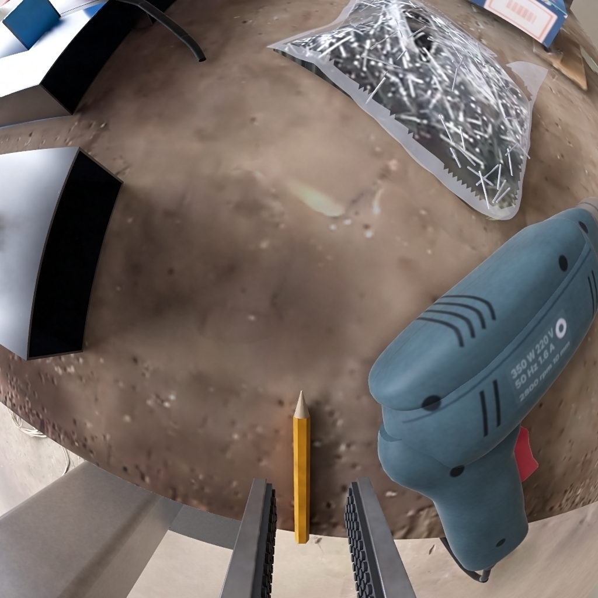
distance from camera to point [198, 257]: 13.1cm
the black strap at [179, 34] camera distance: 12.4cm
point [463, 441] camera distance: 8.3cm
point [299, 417] distance from viewpoint: 12.0cm
measured depth of the blue gray electric drill at [437, 449]: 8.7cm
estimated depth of point [242, 263]: 13.1cm
depth to the yellow pencil at [301, 438]: 11.9cm
